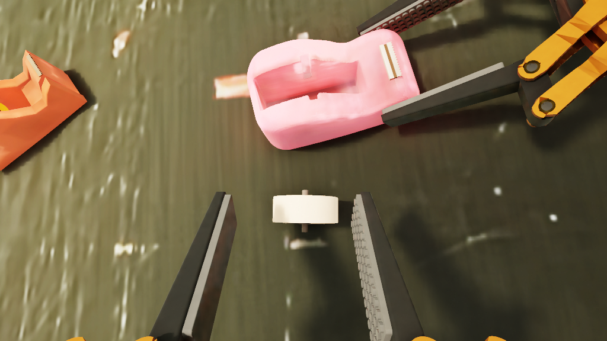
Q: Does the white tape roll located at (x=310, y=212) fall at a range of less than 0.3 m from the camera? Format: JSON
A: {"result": true}
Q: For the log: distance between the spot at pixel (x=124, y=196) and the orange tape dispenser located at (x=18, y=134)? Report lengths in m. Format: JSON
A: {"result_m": 0.090}
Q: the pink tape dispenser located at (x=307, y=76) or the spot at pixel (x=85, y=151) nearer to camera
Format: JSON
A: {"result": "pink tape dispenser located at (x=307, y=76)"}
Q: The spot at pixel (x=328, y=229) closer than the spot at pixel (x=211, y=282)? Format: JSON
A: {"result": false}
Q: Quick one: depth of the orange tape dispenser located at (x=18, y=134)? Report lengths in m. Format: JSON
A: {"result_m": 0.223}
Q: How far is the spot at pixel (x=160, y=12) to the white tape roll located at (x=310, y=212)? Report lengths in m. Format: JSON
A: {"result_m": 0.207}
